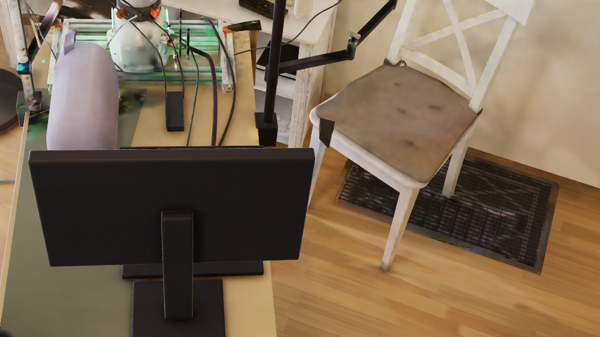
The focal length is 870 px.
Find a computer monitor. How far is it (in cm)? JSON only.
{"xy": [247, 214], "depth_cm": 166.8}
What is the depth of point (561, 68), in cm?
297.4
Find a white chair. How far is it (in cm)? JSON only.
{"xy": [521, 11], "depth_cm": 255.8}
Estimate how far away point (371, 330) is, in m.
2.80
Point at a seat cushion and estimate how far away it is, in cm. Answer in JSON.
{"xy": [428, 129], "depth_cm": 273.1}
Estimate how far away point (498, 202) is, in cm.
322.0
